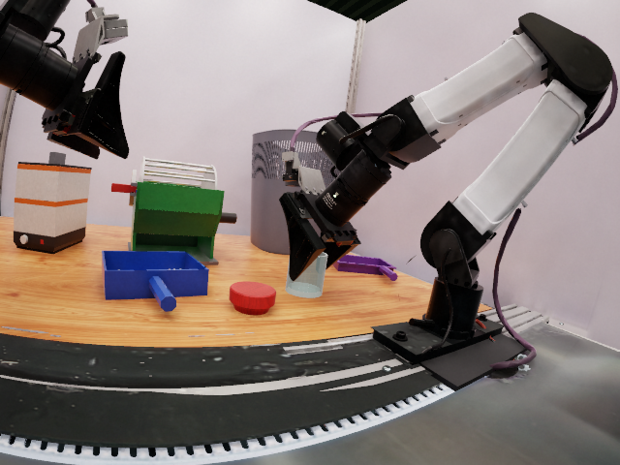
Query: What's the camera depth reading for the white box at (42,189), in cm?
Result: Around 39 centimetres
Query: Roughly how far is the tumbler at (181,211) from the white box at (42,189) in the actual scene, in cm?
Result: Around 27 centimetres
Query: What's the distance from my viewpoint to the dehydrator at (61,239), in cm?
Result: Around 43 centimetres
